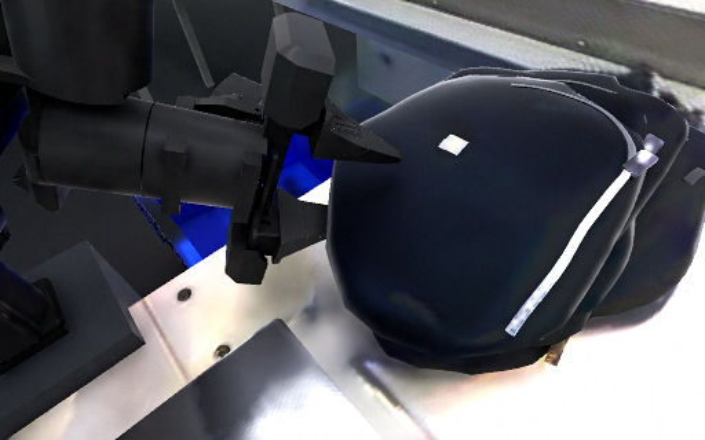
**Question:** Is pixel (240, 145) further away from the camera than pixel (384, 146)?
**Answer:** No

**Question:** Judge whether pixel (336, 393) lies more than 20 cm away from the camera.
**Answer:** Yes

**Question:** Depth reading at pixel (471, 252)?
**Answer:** Maybe 23.2 cm.

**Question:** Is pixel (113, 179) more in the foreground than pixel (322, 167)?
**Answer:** Yes

